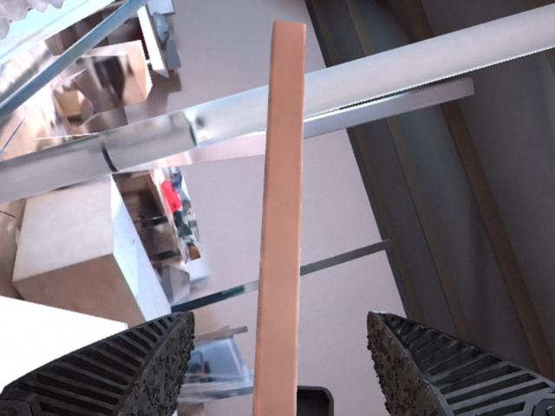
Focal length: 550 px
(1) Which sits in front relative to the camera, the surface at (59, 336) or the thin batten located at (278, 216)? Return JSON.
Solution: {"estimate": "thin batten located at (278, 216)"}
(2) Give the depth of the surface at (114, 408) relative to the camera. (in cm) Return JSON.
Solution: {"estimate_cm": 10.3}
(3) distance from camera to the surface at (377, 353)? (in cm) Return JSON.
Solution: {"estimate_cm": 14.1}
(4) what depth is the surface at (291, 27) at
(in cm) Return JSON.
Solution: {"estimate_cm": 21.1}
